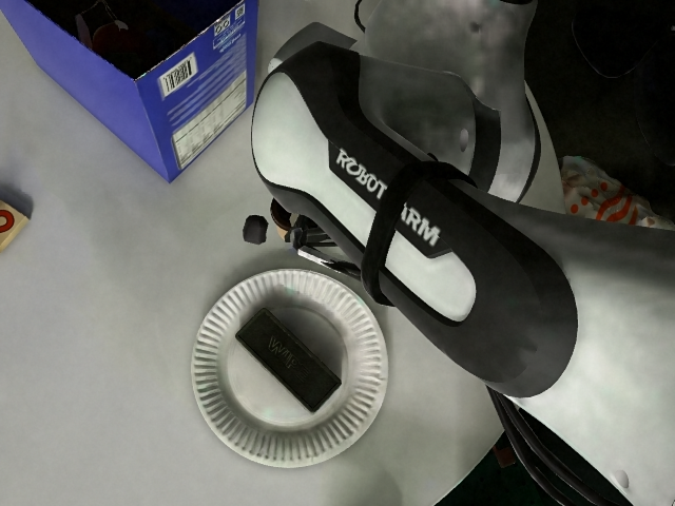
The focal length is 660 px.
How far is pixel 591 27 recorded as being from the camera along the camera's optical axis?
2.205 metres

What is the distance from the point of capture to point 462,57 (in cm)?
39.7

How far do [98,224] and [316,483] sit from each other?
15.83 inches

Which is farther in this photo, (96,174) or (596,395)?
(96,174)

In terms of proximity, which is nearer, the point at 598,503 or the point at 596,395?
the point at 596,395

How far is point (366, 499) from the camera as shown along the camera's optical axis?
73.4 centimetres

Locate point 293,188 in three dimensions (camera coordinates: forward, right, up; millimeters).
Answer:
(359, -24, 35)

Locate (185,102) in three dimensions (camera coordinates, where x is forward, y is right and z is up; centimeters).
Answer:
(69.9, -16.2, 16.0)

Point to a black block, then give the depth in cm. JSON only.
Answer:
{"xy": [282, 358], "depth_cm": 73.8}

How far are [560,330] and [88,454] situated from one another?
0.635 meters

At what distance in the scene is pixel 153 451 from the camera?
727 millimetres

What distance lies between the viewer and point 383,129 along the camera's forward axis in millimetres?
321

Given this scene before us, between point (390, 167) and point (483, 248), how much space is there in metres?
0.066

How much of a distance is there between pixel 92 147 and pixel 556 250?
0.718 m

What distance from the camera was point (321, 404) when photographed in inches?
28.47

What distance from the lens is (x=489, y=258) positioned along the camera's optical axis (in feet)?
0.795

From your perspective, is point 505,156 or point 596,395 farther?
point 505,156

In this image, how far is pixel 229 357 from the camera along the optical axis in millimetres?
764
